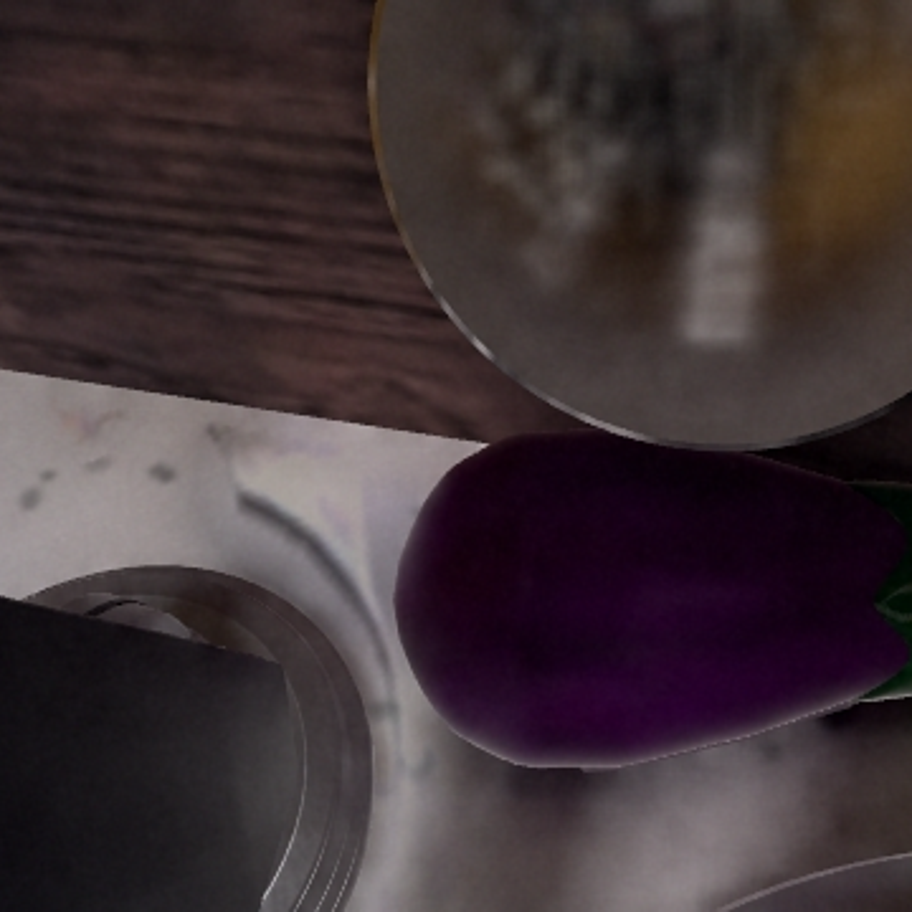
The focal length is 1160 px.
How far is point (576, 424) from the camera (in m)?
0.14
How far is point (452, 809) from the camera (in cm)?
11.7
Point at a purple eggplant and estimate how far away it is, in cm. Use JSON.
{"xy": [561, 571], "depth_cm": 9.8}
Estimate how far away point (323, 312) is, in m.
0.13
